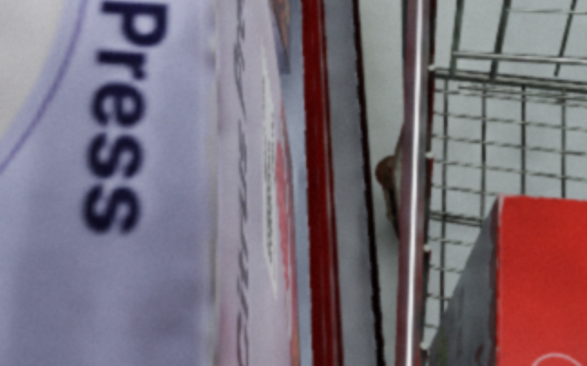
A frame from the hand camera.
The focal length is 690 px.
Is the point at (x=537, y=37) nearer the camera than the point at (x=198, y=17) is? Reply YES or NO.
NO
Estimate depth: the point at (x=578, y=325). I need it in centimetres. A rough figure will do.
27 centimetres
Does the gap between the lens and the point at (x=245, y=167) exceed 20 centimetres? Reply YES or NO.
NO
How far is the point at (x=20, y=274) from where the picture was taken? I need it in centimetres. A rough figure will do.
7 centimetres
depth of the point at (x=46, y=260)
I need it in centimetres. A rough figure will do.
7 centimetres
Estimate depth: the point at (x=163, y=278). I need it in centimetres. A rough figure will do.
7 centimetres
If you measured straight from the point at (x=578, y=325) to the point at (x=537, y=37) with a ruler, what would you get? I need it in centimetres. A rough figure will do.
97 centimetres
